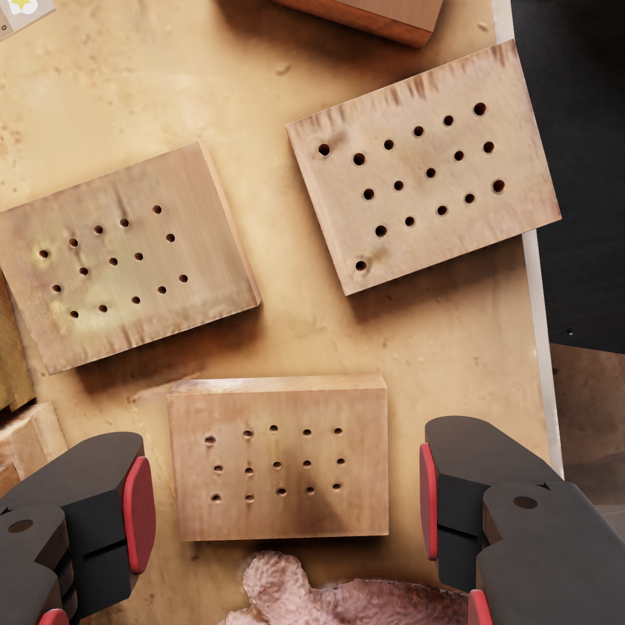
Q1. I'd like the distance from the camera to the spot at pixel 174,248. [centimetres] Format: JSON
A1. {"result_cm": 19.6}

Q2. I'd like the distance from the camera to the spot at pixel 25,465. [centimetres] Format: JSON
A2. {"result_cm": 19.8}

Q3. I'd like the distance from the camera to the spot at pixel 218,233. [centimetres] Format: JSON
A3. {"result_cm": 19.5}

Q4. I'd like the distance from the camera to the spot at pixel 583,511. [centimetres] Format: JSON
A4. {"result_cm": 12.9}

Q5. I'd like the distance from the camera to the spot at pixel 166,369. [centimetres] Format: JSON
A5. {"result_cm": 22.5}

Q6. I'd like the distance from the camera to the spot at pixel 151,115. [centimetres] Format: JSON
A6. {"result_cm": 20.6}

